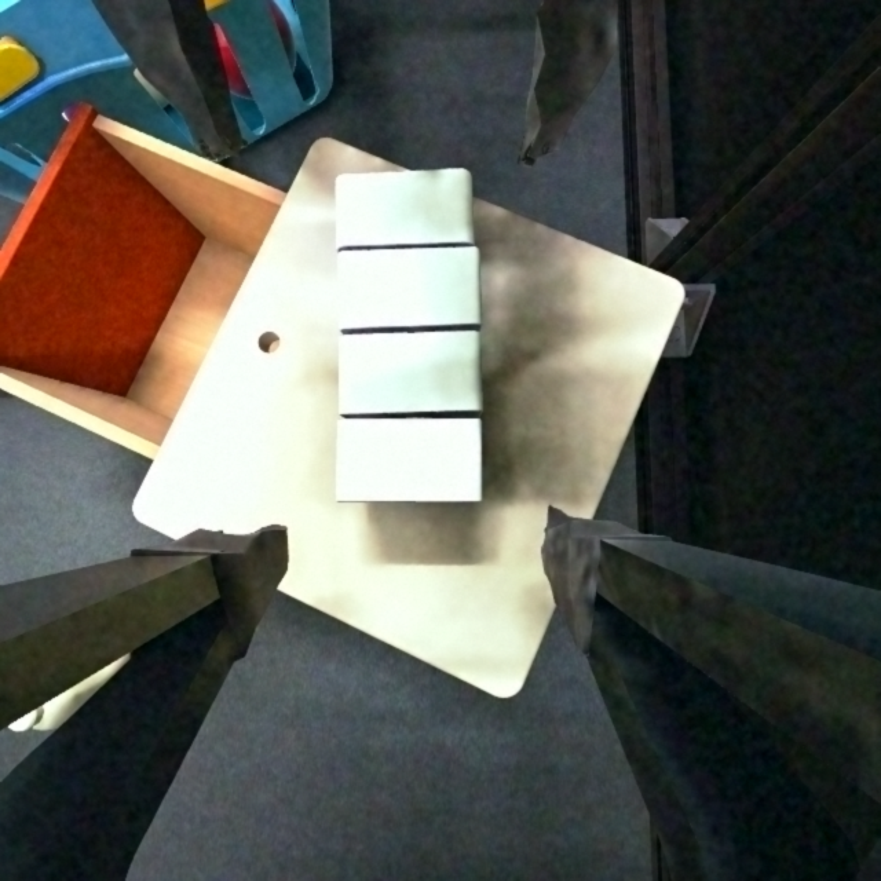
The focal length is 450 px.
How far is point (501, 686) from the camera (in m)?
0.143
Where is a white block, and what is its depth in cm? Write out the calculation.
Pixel: (368, 205)
Opposite edges: (336, 213), (473, 206)
Size in the image = √((473 − 336)² + (213 − 206)²) = 137 px
True size ≈ 3.6 cm
Distance = focal length × true size ÷ size in the image = 450 × 3.6 ÷ 137 = 11.8 cm
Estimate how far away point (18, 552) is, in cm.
25.7
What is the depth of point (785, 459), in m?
0.175
